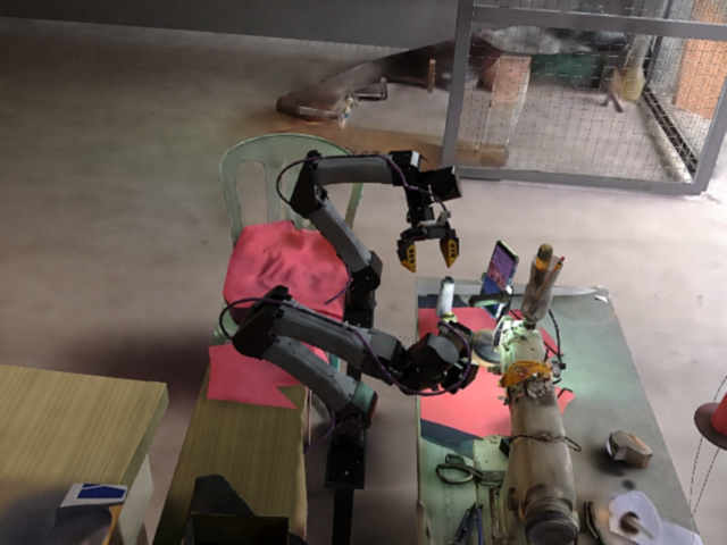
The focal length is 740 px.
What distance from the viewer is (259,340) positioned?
1372 millimetres

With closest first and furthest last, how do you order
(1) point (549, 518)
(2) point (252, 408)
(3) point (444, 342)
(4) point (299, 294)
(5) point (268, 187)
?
(1) point (549, 518) → (3) point (444, 342) → (2) point (252, 408) → (4) point (299, 294) → (5) point (268, 187)

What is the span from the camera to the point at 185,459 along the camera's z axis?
1.921m

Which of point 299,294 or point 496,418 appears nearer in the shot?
point 496,418

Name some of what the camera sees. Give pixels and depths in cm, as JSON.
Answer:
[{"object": "large scissors", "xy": [489, 480], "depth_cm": 148.5}, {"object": "open box", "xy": [245, 536], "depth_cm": 157.8}, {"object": "light green plastic chair", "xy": [295, 150], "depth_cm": 246.5}, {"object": "phone", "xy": [500, 268], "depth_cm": 166.4}]

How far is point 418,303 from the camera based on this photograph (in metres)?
1.944

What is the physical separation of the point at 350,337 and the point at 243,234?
1.224 metres

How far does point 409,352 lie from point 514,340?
0.269 metres

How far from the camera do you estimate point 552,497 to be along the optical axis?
4.035ft

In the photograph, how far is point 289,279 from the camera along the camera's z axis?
7.920 feet

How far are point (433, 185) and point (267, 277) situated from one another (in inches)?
35.64

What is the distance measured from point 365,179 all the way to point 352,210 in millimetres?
761

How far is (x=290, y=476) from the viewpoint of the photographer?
6.222 ft

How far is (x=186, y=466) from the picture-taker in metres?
1.903

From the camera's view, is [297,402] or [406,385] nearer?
[406,385]

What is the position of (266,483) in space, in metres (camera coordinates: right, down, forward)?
(-0.247, 0.536, 1.875)

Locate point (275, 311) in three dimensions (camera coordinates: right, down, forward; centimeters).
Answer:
(-16.0, 7.1, 134.3)

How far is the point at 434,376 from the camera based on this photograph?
53.30 inches
